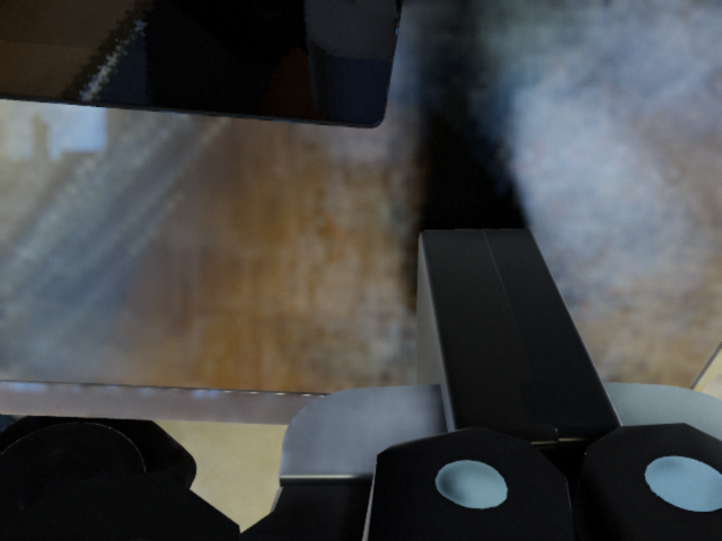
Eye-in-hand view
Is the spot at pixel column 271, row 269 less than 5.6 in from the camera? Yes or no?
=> Yes.
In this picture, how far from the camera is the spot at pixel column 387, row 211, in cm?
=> About 8 cm from the camera.
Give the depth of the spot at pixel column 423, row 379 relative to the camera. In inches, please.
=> Roughly 3 in from the viewpoint.
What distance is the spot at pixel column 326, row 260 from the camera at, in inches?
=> It's roughly 3 in from the lens.
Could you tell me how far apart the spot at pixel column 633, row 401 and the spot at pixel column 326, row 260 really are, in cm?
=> About 4 cm.
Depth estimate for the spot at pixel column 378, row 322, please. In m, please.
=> Roughly 0.10 m.
